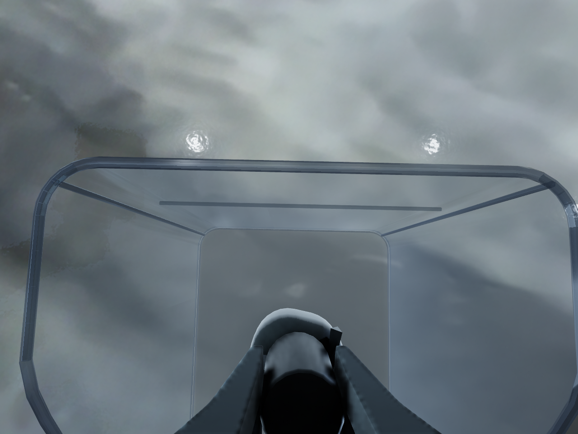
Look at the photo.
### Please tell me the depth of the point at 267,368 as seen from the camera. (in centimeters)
10.8

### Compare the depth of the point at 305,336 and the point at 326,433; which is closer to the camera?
point at 326,433

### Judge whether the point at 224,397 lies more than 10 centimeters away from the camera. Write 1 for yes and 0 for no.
0

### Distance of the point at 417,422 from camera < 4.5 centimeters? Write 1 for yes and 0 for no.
0

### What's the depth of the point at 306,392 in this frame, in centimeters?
8.9

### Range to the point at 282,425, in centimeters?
8.8

